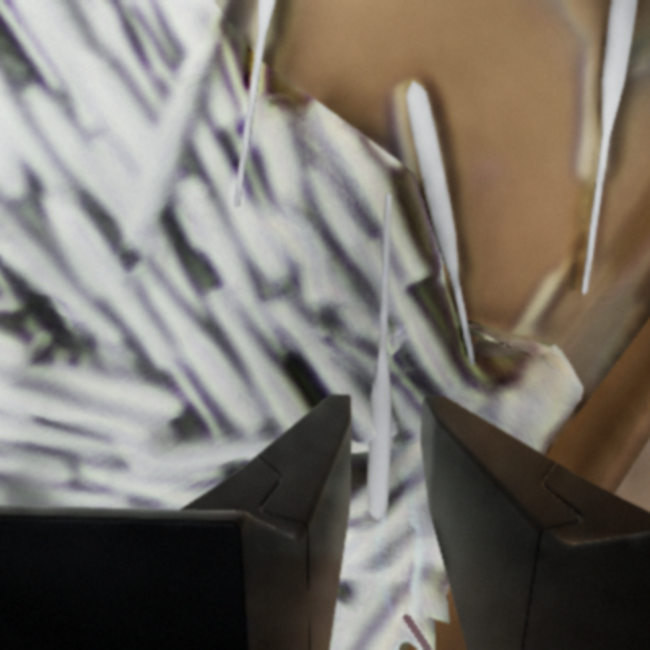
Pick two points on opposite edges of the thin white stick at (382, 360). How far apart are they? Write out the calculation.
Physical size: about 8.8 cm
Edge pixels: (376, 519), (389, 193)
Apparent size = sqrt((389 - 376)^2 + (519 - 193)^2) = 326 px
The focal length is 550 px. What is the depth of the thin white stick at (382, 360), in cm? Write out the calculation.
Depth = focal length * physical size / apparent size = 550 * 8.8 / 326 = 14.8 cm
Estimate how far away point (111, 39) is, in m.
0.131
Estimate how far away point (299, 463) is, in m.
0.071
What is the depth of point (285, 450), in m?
0.076
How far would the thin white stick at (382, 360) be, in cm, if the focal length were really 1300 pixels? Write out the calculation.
Depth = focal length * physical size / apparent size = 1300 * 8.8 / 326 = 35.1 cm
